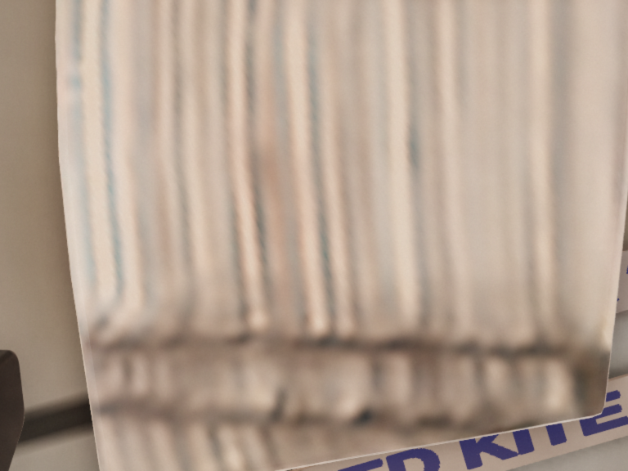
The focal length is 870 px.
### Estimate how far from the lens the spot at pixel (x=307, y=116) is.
4.7in

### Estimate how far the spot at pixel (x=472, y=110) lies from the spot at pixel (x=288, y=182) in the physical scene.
1.1in

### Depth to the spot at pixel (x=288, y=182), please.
4.7in

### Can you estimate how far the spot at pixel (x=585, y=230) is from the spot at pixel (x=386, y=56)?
1.4in

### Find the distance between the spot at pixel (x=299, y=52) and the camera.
4.7in

